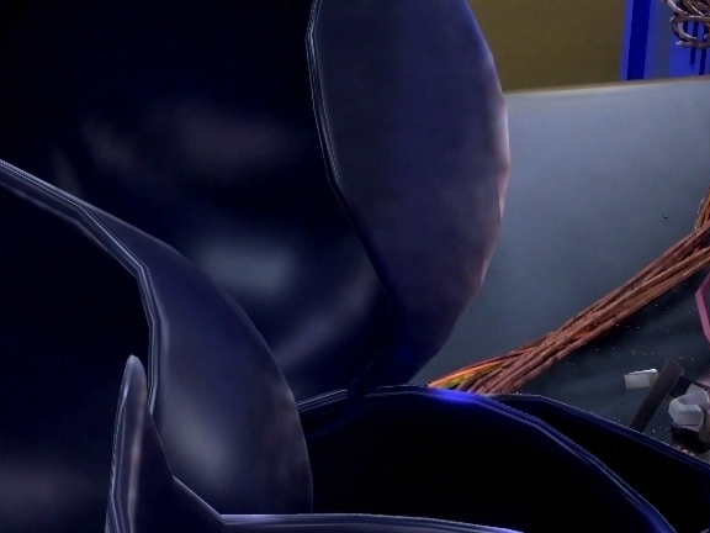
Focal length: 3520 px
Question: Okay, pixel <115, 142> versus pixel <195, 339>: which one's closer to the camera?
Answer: Pixel <195, 339>.

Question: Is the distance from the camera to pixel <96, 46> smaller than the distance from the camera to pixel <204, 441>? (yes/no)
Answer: no

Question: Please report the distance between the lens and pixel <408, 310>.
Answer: Looks like 566mm.

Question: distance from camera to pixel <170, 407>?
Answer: That's 517mm.

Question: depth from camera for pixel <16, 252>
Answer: 568mm, roughly.

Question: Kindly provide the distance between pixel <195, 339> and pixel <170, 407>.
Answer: Just about 14mm.

